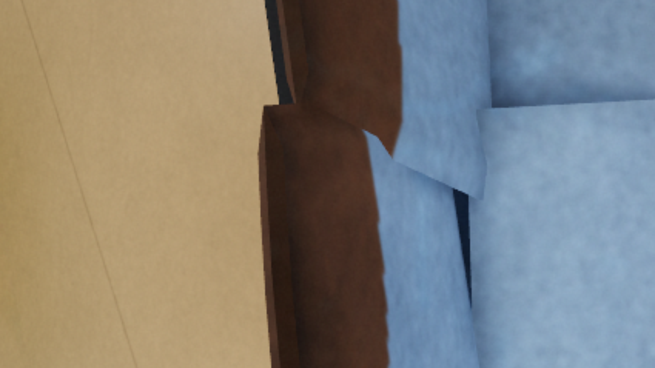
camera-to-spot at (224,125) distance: 146.6 cm
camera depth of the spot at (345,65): 12.3 cm
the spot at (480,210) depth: 15.4 cm
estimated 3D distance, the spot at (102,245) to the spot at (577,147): 167.2 cm
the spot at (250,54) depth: 141.7 cm
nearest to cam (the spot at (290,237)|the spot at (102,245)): The spot at (290,237)
